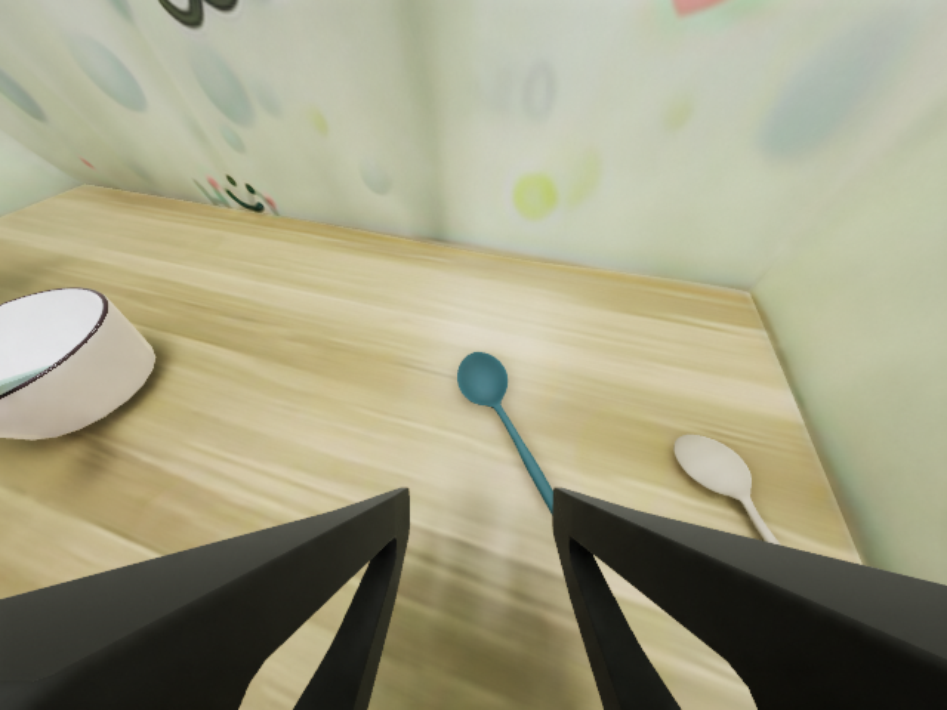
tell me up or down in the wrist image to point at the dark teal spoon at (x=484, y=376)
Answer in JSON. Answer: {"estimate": "up"}
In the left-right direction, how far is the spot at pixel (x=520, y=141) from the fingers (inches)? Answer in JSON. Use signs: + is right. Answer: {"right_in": 1.6}
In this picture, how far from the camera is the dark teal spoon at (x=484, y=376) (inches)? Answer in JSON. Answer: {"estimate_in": 9.1}
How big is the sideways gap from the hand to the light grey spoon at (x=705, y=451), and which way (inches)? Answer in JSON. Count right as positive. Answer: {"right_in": 6.0}
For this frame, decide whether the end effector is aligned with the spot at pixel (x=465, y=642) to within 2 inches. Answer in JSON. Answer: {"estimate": false}
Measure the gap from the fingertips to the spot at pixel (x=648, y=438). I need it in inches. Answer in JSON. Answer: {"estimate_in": 6.9}
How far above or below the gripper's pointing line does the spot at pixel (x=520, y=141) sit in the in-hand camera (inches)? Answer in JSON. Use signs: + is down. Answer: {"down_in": -9.1}
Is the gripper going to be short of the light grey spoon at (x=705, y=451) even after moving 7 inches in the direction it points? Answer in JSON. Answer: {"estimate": false}
